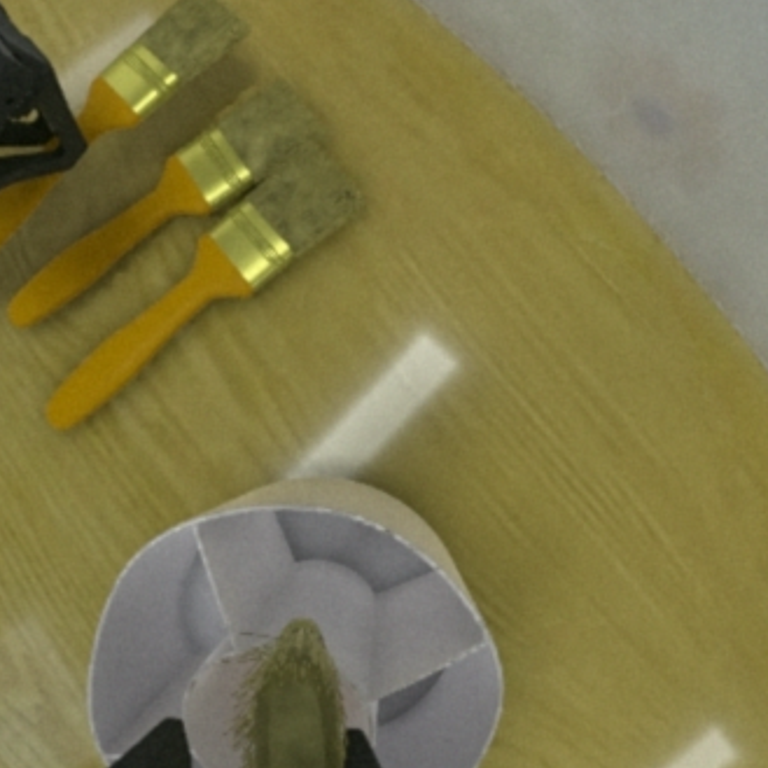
How far ahead of your fingertips is the point at (176, 596), counting only the way the gripper faces?
a. 0.071 meters
b. 0.037 meters
c. 0.135 meters
=> c
I need to point straight at the point at (444, 87). How much left/right, how much up/down?
a. 0.064 meters left, 0.151 meters up
b. 0.064 meters left, 0.151 meters down
c. 0.064 meters right, 0.151 meters up
d. 0.064 meters right, 0.151 meters down
=> c
Should you shift left or right to be lined up with the point at (176, 596)?
a. left
b. right
=> a
Tell me how much farther the gripper must advance to line up with the point at (444, 87).
a. 0.139 meters
b. 0.230 meters
=> b
